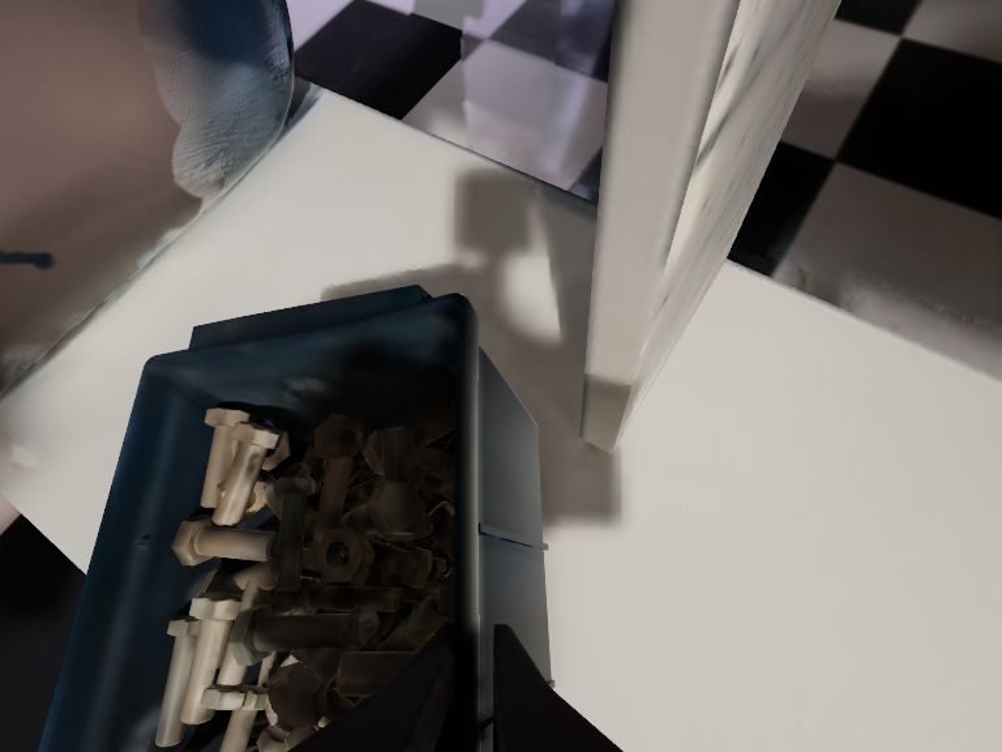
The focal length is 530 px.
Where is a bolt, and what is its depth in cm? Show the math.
Position in the image: (292, 568)
Opposite edges: (294, 478), (294, 594)
Size in pixels = 594 - 478 = 116 px
True size ≈ 3.1 cm
Distance from the camera = focal length · true size / size in pixels = 530 · 3.1 / 116 = 14.2 cm
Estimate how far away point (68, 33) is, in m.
0.218
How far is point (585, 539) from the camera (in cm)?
21.5
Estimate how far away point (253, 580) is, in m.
0.145
